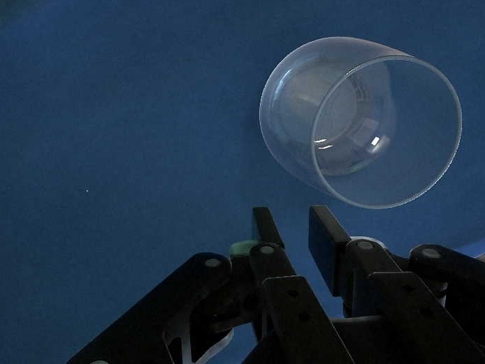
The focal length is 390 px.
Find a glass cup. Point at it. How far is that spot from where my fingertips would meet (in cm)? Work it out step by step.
Where the fingertips would meet: at (288, 227), depth ~ 17.2 cm
Glass cup: at (363, 111), depth ~ 27.2 cm
Ahead = object depth - fingertip depth = 27.2 - 17.2 = 10.0 cm
Right of the fingertips ~ 7.0 cm
Down from the fingertips ~ -6.4 cm
Total distance = sqrt(ahead**2 + right**2 + down**2) = sqrt(10.0**2 + 7.0**2 + (-6.4)**2) = 13.8 cm
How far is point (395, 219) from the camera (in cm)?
30.3
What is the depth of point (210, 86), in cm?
27.4
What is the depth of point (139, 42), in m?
0.265
